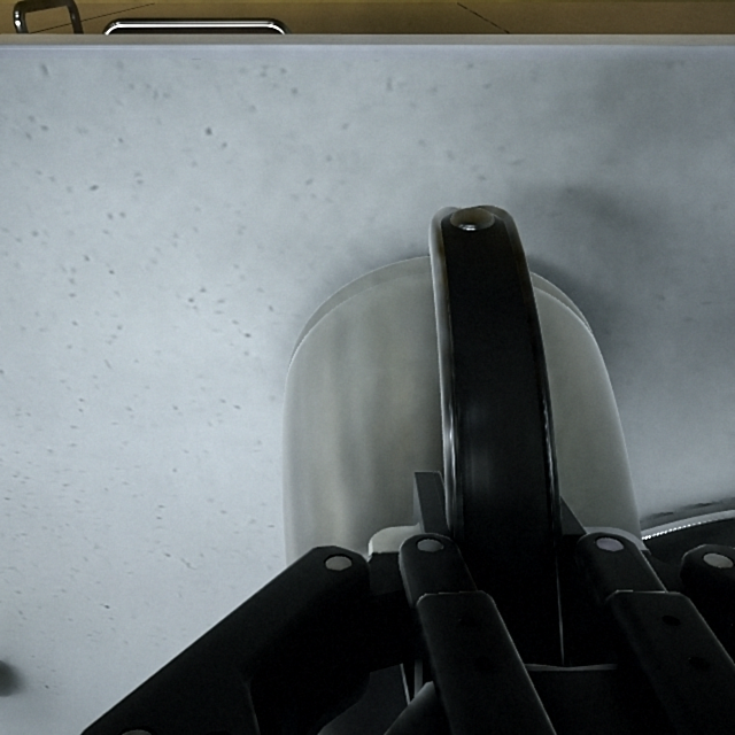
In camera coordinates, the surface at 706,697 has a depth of 3 in.
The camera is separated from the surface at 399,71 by 10 in.
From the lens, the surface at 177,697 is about 3 in away.
